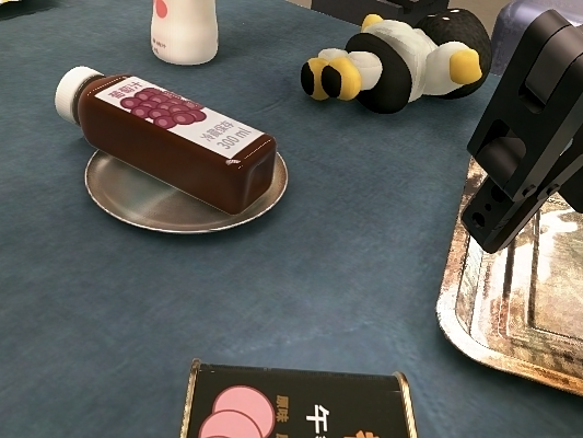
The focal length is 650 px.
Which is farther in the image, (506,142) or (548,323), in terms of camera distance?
(548,323)

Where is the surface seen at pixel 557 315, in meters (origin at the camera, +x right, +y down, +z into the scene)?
(0.159, 0.058, 0.387)

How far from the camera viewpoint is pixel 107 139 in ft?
1.47

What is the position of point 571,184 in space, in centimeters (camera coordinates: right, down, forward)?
(12.6, -1.5, 29.1)

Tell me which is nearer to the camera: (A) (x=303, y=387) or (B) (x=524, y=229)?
(A) (x=303, y=387)

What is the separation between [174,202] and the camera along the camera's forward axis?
0.44 metres

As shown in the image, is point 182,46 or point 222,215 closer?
point 222,215

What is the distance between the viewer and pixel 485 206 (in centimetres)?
24.6

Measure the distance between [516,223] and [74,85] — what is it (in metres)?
0.33

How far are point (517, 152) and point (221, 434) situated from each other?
14.7 centimetres

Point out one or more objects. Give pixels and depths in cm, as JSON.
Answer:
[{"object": "brown bottle", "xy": [111, 123], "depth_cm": 43.8}]

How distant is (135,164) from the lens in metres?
0.45

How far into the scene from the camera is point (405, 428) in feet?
0.83

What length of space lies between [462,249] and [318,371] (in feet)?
0.55

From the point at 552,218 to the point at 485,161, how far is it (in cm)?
28.3

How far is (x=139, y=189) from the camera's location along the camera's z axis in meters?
0.45

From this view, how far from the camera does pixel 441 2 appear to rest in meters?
0.91

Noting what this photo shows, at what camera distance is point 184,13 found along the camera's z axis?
1.932 feet
